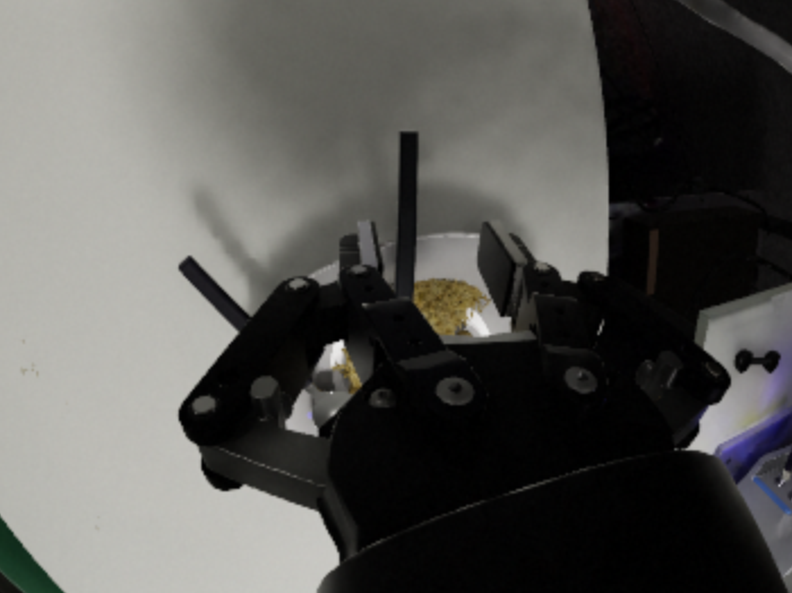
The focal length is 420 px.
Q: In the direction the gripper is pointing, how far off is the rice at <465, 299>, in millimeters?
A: around 76 mm
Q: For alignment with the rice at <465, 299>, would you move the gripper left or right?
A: right
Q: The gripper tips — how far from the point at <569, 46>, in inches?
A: around 7.8 in
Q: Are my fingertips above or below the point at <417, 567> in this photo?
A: above
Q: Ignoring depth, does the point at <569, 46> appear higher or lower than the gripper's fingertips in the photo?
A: higher
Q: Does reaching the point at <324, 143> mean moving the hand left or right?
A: left
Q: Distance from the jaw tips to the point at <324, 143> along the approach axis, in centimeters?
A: around 11.0 cm
